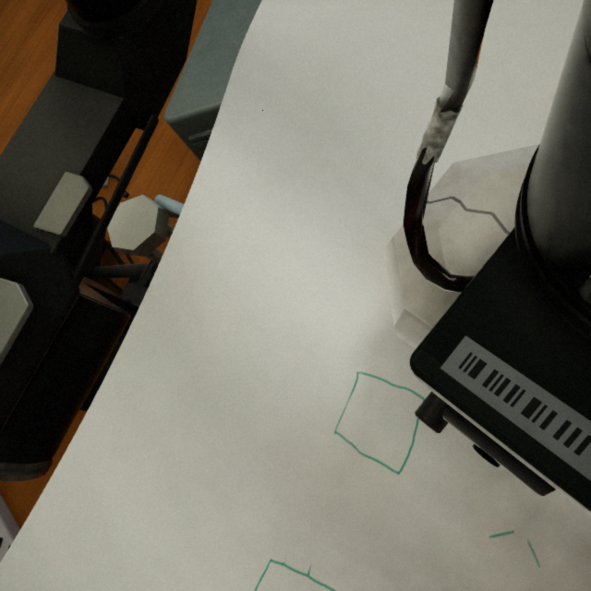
(1) In terms of distance from the camera, does point (437, 159) exceed point (479, 482)? Yes or no?
Solution: No
(2) In terms of distance from the camera, does point (284, 554) exceed point (316, 80)? Yes or no?
Solution: No
(3) In terms of distance from the camera, does point (346, 345) exceed point (30, 325)? Yes or no?
Solution: No
